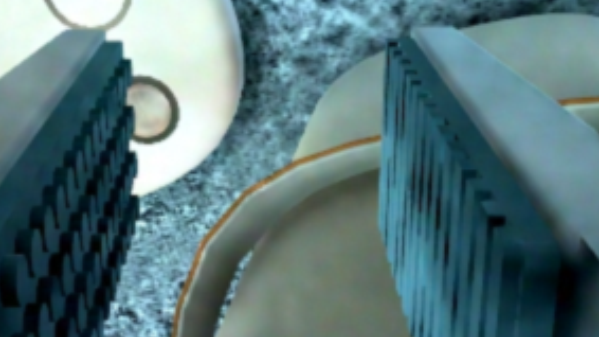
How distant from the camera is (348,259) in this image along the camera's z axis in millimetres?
158

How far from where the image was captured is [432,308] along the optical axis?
0.08m

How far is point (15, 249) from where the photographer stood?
6.1cm

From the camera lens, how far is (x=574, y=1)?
0.867 feet

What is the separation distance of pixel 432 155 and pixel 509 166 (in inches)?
0.55

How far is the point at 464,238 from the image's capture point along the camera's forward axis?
0.07 metres

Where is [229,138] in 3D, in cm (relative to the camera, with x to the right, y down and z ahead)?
(-2.0, -0.8, 29.2)

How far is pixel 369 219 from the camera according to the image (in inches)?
6.69

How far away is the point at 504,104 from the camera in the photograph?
8.1cm

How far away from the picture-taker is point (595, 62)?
8.69 inches

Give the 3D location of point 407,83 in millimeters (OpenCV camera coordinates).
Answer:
(10, -8, 95)

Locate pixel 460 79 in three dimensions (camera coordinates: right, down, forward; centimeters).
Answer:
(1.4, -0.8, 8.9)

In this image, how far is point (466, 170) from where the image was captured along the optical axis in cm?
6.9
